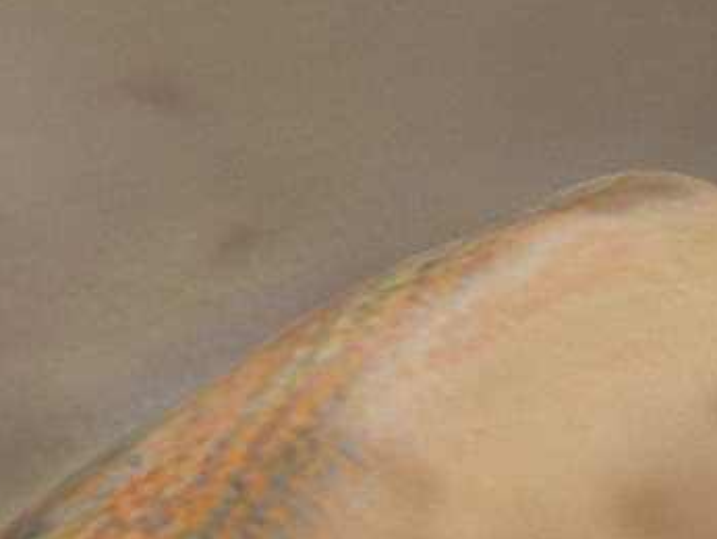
Depth of the spot at pixel (349, 152) from the viewer in meters?
=> about 0.693 m
I'd like the distance from the camera to the spot at pixel (498, 13). Give it in meters.
=> about 0.708 m
Relative to the camera, is the spot at pixel (626, 5) farther off than the spot at pixel (614, 285)? (yes/no)
=> yes
Next, the distance between the spot at pixel (693, 341) and the spot at pixel (438, 477). Give it in meters.
=> about 0.036 m
Compute the depth of the spot at pixel (693, 341) in camera coordinates. Give it in meters.
=> about 0.570 m
Checking: how far is the spot at pixel (222, 133) from my camera right now in meters?
=> about 0.690 m
Give the 3D distance separating the spot at pixel (222, 133) and the spot at pixel (626, 5). Give it in meters.
=> about 0.063 m
Tell me the distance between the camera and the spot at pixel (438, 477). Give it in meters.
=> about 0.554 m
